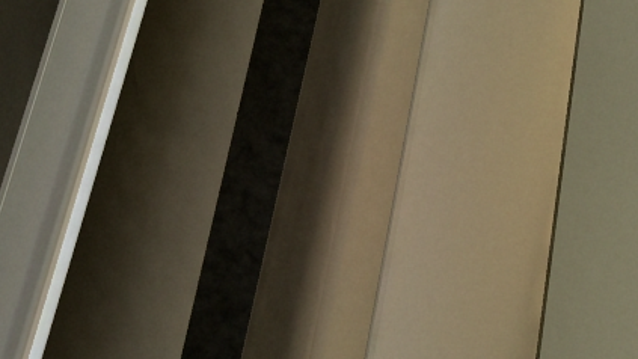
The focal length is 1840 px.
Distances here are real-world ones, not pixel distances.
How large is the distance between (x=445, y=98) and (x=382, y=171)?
0.070m

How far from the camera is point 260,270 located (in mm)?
1482

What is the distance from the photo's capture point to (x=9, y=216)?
600mm

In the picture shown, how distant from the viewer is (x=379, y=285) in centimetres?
35.1

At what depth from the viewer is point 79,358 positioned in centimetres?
61.2

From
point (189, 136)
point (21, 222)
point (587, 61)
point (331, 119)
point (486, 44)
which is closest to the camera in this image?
point (486, 44)

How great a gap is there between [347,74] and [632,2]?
0.118 metres

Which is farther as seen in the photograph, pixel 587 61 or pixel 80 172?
pixel 587 61

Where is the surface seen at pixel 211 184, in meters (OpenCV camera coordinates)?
(-0.038, 0.002, 0.654)

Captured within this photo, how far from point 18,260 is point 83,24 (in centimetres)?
9.7

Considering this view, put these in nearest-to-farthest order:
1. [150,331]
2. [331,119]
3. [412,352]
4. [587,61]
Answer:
[412,352]
[150,331]
[587,61]
[331,119]

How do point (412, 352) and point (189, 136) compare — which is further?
point (189, 136)

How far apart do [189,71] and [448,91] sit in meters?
0.314

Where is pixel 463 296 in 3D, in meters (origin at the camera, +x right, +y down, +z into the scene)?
(0.027, 0.022, 0.348)

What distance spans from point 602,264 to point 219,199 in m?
0.868

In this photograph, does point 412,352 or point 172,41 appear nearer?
point 412,352

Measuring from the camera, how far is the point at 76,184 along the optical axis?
0.534 meters

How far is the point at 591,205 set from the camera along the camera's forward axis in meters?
0.675

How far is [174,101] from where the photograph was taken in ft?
2.195

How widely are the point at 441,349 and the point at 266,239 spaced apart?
3.800 feet

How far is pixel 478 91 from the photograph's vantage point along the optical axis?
0.373 metres

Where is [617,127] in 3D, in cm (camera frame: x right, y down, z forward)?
(11.3, -2.0, 69.5)

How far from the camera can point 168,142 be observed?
66.0 centimetres
